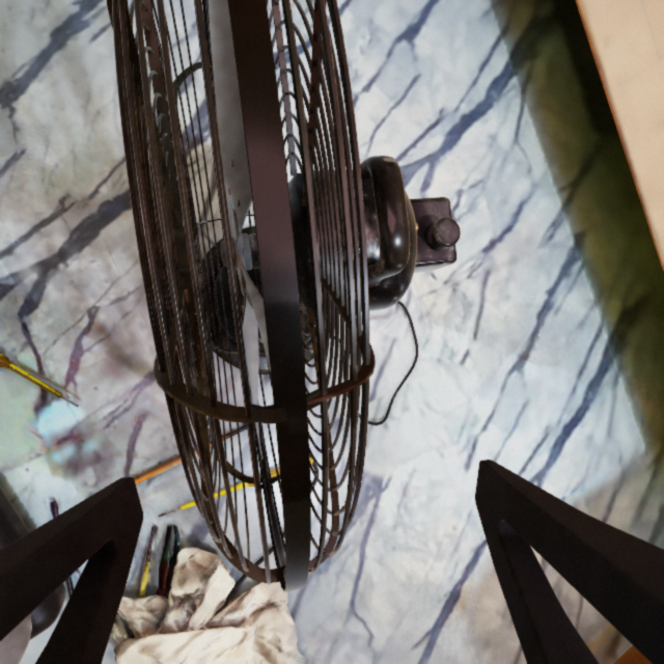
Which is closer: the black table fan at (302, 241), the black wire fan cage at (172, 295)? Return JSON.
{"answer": "black wire fan cage"}

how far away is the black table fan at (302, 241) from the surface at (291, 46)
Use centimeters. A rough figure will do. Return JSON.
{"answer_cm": 18}

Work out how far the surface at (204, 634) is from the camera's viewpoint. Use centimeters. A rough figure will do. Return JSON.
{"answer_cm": 57}

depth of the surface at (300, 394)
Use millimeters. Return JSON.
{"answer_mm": 125}

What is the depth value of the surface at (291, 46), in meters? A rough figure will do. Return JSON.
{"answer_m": 0.12}

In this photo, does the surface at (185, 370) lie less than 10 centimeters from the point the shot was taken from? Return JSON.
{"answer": false}

